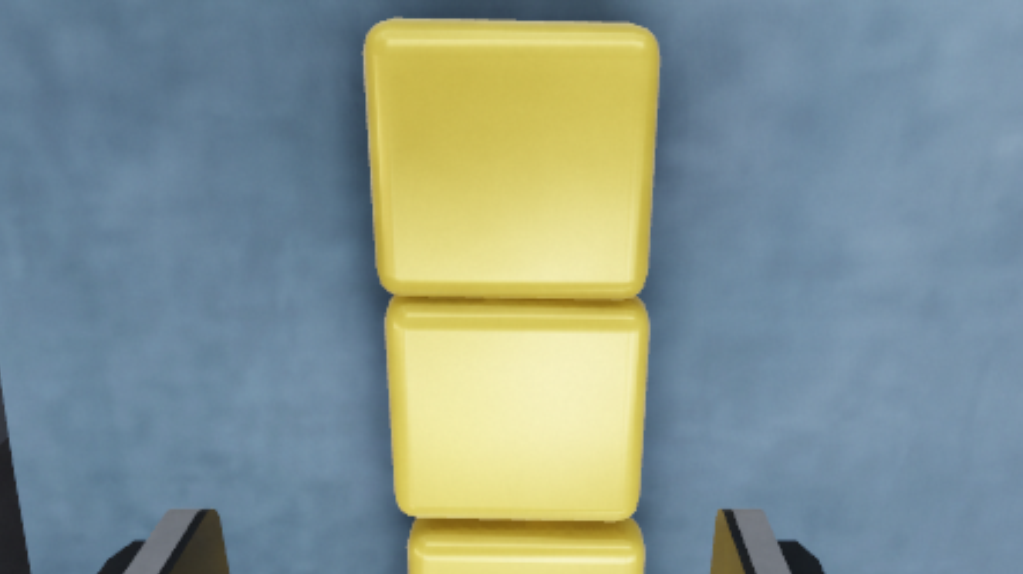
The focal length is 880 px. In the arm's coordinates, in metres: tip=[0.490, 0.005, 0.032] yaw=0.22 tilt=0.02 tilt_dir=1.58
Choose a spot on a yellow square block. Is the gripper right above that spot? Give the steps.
Yellow square block: at (475, 158)
Going straight down, the gripper lands at: (488, 372)
Gap right in the image ≈ -0.002 m
Gap up in the image ≈ 0.054 m
Image right, in the arm's axes = (cos(yaw), sin(yaw)) = (cos(0.22), sin(0.22)) = (0.976, 0.218)
Image up, in the arm's axes = (-sin(yaw), cos(yaw)) = (-0.218, 0.976)
Move = gap right * image right + gap up * image up = -0.002 * (0.976, 0.218) + 0.054 * (-0.218, 0.976) = (-0.014, 0.052) m
New position = tip + move = (0.490, 0.005) + (-0.014, 0.052) = (0.476, 0.057) m
Distance to move = sqrt((-0.014)^2 + 0.052^2) = 0.054 m
Lined up (within 0.02 m)? 0.054 >= 0.02, so no
